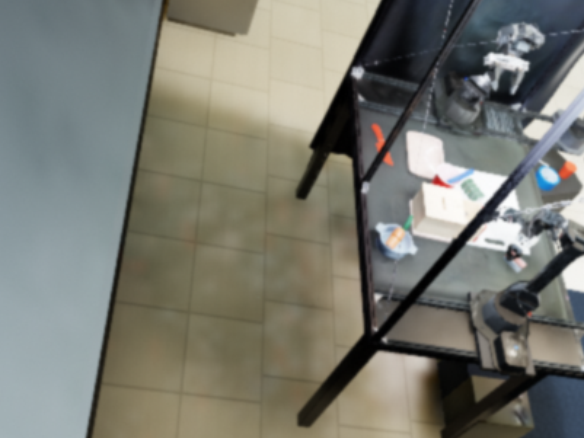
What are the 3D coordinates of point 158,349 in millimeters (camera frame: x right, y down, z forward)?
(-518, 506, 2765)

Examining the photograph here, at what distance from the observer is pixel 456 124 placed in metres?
2.830

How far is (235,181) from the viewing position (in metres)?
3.375

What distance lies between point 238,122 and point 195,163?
0.373 meters

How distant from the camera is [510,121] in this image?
301.3cm

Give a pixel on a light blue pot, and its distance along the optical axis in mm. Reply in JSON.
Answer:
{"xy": [391, 255], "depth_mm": 2349}

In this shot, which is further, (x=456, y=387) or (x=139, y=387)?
(x=456, y=387)

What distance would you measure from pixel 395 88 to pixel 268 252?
35.64 inches

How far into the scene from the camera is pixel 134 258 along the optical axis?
2.970 metres

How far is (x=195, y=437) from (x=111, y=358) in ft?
1.419

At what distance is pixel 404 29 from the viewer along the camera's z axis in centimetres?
271.7

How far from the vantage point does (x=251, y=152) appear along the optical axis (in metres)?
3.514

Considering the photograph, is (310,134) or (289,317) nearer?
(289,317)

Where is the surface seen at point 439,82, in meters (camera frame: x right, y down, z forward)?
(0.609, -0.567, 2.963)

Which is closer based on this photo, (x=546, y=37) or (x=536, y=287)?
(x=536, y=287)

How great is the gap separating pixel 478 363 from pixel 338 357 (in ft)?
2.757

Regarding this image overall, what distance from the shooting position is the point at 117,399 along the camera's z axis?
8.550 feet

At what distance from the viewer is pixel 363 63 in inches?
112.60
